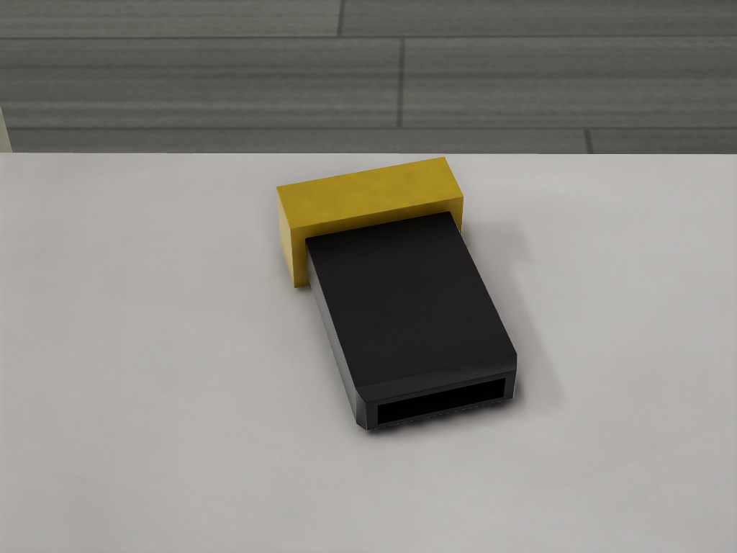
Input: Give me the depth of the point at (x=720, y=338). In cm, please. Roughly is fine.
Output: Maybe 25 centimeters.
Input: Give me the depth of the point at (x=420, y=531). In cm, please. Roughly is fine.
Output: Maybe 21 centimeters.
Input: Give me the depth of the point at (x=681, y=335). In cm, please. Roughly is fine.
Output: Maybe 25 centimeters.
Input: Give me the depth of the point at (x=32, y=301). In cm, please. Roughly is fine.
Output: Maybe 26 centimeters.
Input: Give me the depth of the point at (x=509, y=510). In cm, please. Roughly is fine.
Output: Maybe 21 centimeters.
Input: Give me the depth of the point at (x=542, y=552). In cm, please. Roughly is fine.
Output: Maybe 21 centimeters.
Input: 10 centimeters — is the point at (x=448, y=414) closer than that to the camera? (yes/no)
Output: no
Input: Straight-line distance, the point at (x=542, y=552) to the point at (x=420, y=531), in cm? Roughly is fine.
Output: 2 centimeters or so.
